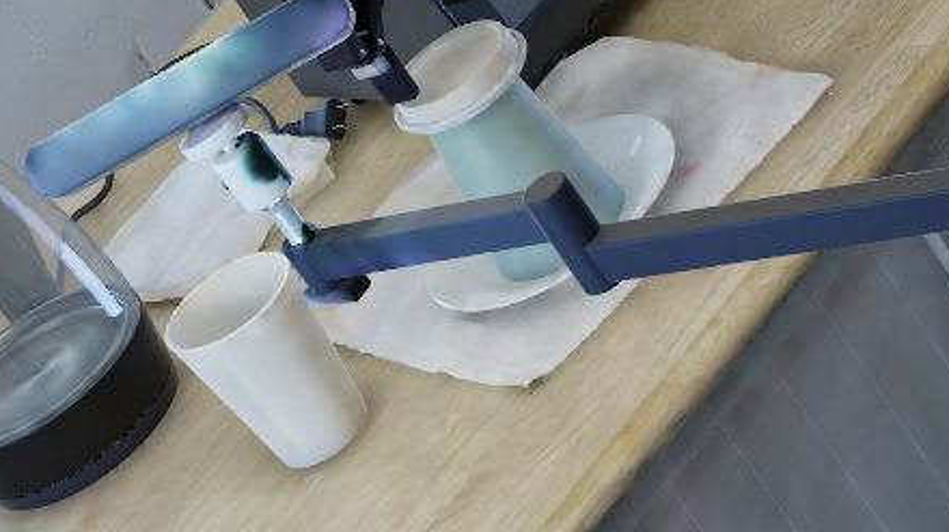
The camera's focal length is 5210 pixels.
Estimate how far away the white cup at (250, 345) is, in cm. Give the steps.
Physical size ≈ 12.7 cm
Edge pixels: (211, 273), (314, 463)
Size in pixels = √((314 − 211)² + (463 − 273)²) = 216 px
Distance = focal length × physical size / size in pixels = 5210 × 12.7 / 216 = 306.3 cm
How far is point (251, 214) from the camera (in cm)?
333.3
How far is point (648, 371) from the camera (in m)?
2.92
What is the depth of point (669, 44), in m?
3.20
